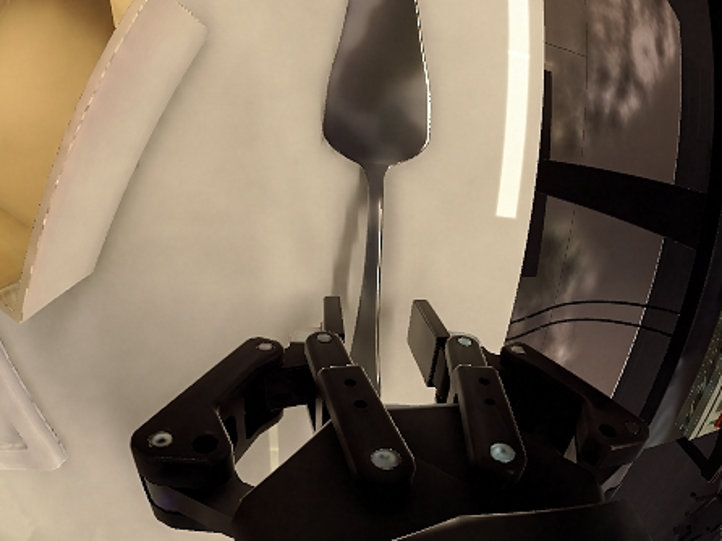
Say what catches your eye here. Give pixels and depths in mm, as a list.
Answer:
- small cream box (81, 55): 128 mm
- steel cake server (395, 101): 156 mm

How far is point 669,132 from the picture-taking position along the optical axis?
1.041 m

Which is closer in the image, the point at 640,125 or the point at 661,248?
the point at 640,125

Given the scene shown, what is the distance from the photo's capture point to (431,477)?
7.1 centimetres

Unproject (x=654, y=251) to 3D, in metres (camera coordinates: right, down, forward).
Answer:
(1.109, -0.097, 1.180)

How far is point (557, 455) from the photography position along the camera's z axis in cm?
7.8

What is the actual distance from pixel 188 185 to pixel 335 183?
0.217 ft

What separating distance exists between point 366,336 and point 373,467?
99mm

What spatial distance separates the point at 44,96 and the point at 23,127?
20mm

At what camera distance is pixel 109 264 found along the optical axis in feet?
0.545

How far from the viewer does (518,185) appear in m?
0.176

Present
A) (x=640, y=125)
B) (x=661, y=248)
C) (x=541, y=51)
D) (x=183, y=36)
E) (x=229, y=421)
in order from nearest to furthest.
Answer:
1. (x=229, y=421)
2. (x=183, y=36)
3. (x=541, y=51)
4. (x=640, y=125)
5. (x=661, y=248)

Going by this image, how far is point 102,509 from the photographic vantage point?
0.224m

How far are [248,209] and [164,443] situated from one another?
0.387 feet

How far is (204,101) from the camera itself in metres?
0.149

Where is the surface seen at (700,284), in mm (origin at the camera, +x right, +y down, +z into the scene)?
(391, 4, 329)

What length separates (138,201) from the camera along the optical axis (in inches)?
6.26

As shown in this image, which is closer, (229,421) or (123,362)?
(229,421)
